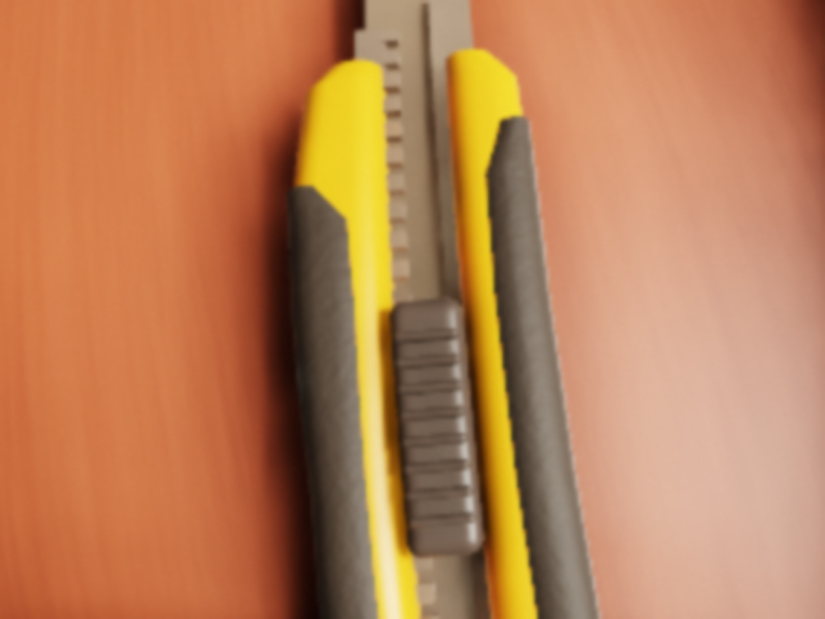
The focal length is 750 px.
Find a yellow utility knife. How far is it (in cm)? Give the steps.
Position in the image: (451, 510)
Edge pixels: (302, 429), (566, 408)
Apparent size = √((566 - 302)² + (429 - 408)²) = 265 px
Real size ≈ 3.5 cm
Depth = focal length · real size / apparent size = 750 · 3.5 / 265 = 9.9 cm
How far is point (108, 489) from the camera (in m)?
0.112
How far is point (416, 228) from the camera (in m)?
0.110
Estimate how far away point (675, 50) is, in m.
0.130
